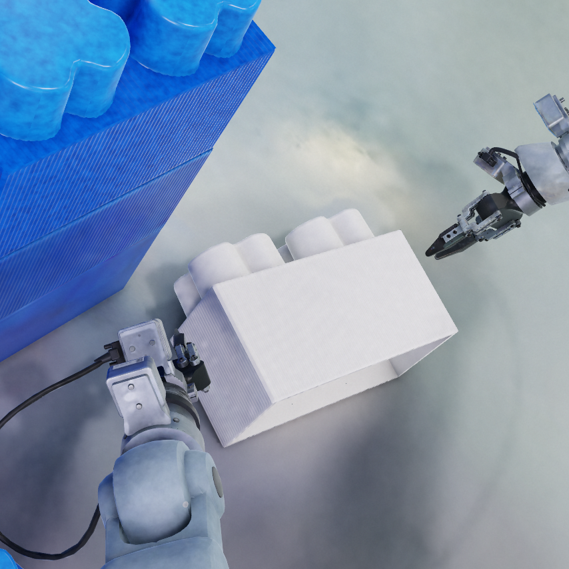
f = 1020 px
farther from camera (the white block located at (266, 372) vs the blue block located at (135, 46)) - the white block
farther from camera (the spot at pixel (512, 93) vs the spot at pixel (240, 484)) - the spot at pixel (512, 93)
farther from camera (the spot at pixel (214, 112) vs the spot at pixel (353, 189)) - the spot at pixel (353, 189)
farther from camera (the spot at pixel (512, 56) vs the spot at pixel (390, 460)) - the spot at pixel (512, 56)
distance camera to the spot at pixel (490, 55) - 6.0 feet
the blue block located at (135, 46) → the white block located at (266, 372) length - 1.4 feet
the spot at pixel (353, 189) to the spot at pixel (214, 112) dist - 2.0 feet
